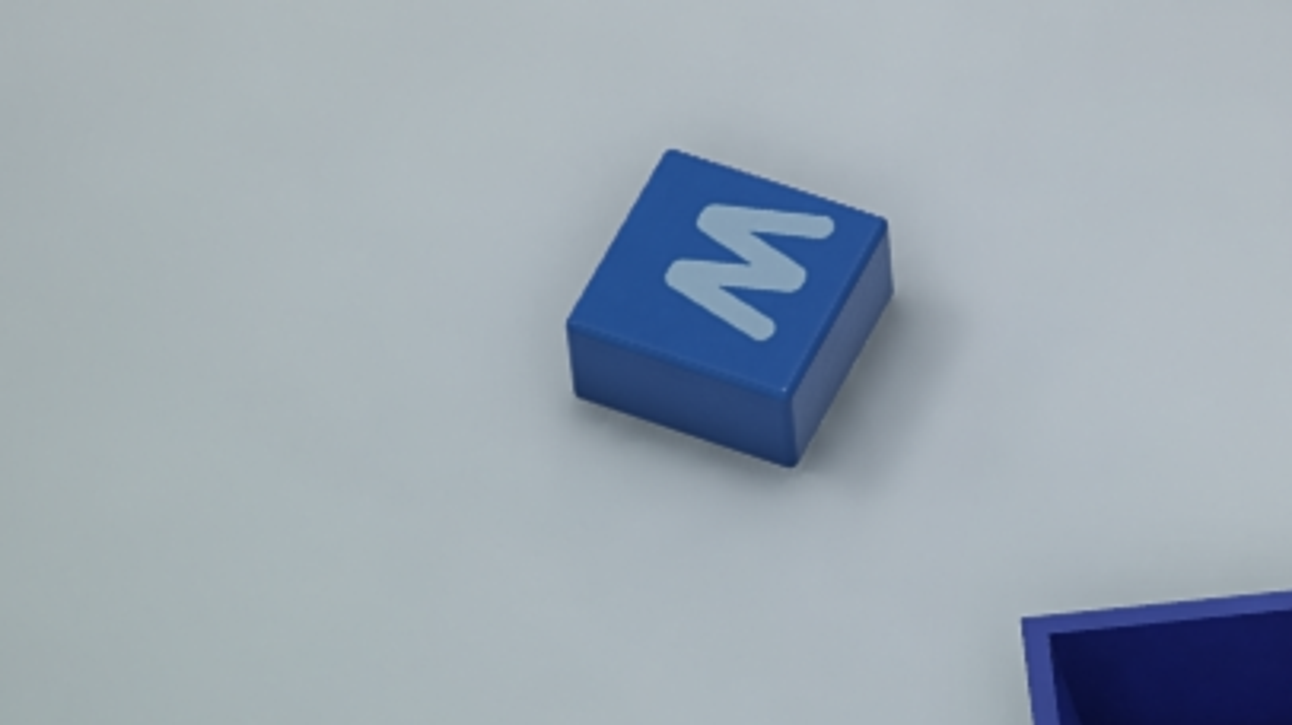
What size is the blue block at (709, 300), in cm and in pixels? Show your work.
Actual size ≈ 3.3 cm
Edge pixels: (598, 263), (861, 351)
Size in pixels = √((861 − 598)² + (351 − 263)²) = 277 px
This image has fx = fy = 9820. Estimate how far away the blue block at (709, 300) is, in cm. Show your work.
Depth = focal length × actual size ÷ size in pixels = 9820 × 3.3 ÷ 277 = 117.0 cm
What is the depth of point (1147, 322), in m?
1.181
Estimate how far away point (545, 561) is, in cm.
116.2
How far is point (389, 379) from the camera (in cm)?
117.8
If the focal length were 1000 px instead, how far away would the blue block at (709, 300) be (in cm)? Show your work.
Depth = focal length × actual size ÷ size in pixels = 1000 × 3.3 ÷ 277 = 11.9 cm
